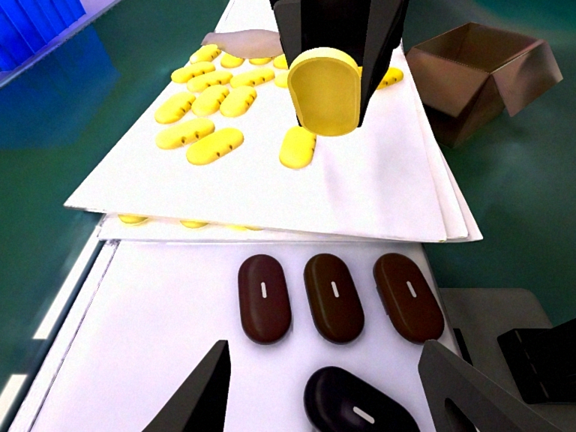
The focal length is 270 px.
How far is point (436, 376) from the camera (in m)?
0.079
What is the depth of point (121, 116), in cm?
47.3
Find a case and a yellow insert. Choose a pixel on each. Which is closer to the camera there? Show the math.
Case: at (331, 272), depth: about 25.4 cm
Yellow insert: at (331, 101), depth: about 18.8 cm
Depths: 18.8 < 25.4
Closer to the camera: yellow insert
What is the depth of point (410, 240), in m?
0.265
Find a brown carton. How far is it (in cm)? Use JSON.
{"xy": [451, 85], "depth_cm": 135.6}
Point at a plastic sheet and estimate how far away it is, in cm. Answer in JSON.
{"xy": [249, 40], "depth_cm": 55.1}
